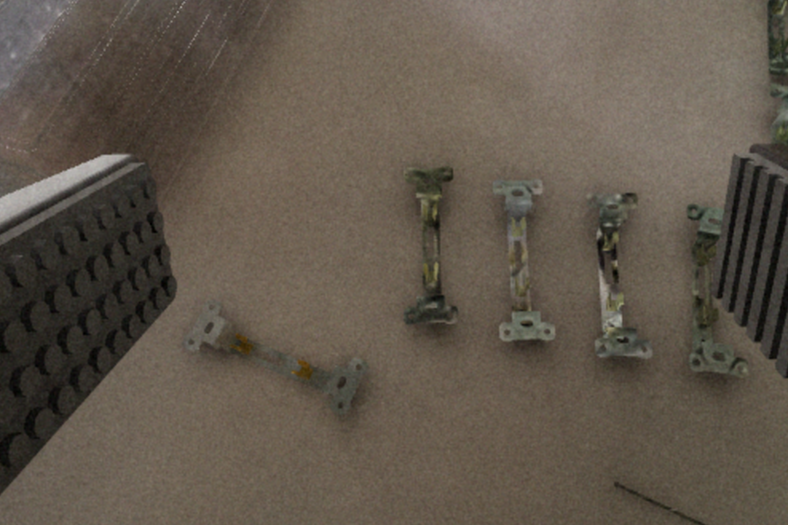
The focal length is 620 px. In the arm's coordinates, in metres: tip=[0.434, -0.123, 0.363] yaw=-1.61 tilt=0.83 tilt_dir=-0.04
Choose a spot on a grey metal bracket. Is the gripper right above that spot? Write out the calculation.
Grey metal bracket: at (297, 366)
Going straight down, the gripper lands at: (456, 435)
Gap right in the picture ≈ -0.092 m
Gap up in the picture ≈ 0.040 m
Picture right, in the arm's axes = (cos(yaw), sin(yaw)) = (cos(-1.61), sin(-1.61)) = (-0.039, -0.999)
Picture up, in the arm's axes = (-sin(yaw), cos(yaw)) = (0.999, -0.039)
Move = gap right · picture right + gap up · picture up = -0.092 · (-0.039, -0.999) + 0.040 · (0.999, -0.039) = (0.044, 0.090) m
Goal = tip + move = (0.434, -0.123) + (0.044, 0.090) = (0.478, -0.033) m
Length of the move = √(0.044² + 0.090²) = 0.100 m
Lined up (within 0.02 m)? 0.100 ≥ 0.02, so no
